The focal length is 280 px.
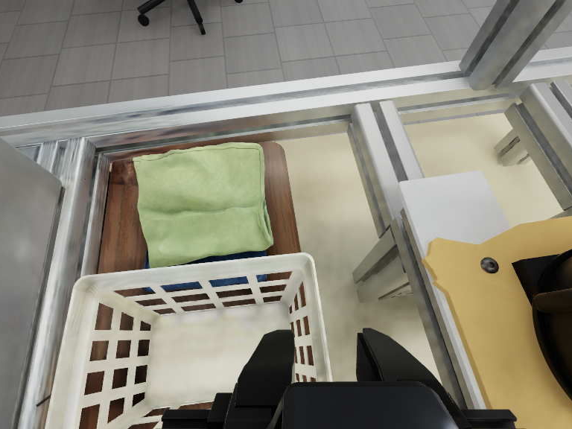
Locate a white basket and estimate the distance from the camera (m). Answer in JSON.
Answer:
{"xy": [220, 340], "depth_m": 0.211}

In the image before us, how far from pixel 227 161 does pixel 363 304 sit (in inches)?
9.25

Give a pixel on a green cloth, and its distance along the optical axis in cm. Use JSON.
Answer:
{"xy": [177, 197], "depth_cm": 23.8}

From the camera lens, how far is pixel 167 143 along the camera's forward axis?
27.6 cm

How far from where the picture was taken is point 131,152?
276mm

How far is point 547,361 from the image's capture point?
12.1 centimetres

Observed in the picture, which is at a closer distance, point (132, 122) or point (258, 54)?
point (132, 122)

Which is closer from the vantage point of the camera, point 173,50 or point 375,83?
point 375,83

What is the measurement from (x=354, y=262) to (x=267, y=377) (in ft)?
0.974

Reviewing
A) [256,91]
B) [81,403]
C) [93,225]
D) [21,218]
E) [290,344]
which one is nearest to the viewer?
[290,344]

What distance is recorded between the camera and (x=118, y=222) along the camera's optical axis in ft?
0.839

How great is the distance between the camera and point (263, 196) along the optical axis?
243 mm

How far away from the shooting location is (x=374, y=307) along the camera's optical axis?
0.340 metres

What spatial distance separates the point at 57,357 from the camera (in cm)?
18.8

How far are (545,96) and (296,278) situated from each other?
0.292 meters

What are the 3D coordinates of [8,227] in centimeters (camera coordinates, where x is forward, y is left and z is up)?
(17.8, 16.9, -0.8)

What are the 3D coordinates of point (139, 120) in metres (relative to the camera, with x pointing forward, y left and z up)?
(0.258, 0.131, 0.085)

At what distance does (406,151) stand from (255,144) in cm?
12.7

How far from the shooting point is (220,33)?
167.9cm
